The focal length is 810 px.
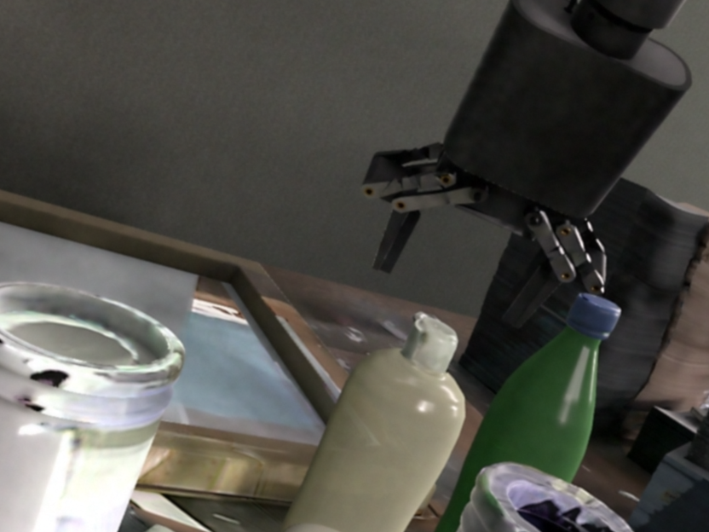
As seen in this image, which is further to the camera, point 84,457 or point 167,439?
point 167,439

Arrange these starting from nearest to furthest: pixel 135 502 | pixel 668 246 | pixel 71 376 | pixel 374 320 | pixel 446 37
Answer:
1. pixel 71 376
2. pixel 135 502
3. pixel 668 246
4. pixel 374 320
5. pixel 446 37

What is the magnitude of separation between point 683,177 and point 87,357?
1511 mm

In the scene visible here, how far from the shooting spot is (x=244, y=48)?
4.116 feet

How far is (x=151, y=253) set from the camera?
1.083 meters

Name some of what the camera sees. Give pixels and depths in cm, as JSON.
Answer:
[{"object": "beige bottle", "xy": [383, 411], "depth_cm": 50.5}]

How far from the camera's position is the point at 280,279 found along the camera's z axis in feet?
4.232

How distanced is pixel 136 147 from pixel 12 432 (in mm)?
902

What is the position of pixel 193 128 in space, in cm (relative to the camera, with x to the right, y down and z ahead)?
(-24.7, -21.2, 127.1)

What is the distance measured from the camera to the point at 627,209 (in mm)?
983

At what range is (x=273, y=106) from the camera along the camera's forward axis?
1304mm

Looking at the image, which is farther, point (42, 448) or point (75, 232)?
point (75, 232)

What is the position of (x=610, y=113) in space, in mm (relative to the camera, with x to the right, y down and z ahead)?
(126, -75, 391)

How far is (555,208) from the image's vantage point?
44.0 cm

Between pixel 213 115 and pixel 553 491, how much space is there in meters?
0.925

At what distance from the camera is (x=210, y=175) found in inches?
51.45

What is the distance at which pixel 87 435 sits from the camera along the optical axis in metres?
0.410

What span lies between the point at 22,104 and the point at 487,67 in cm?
94.7
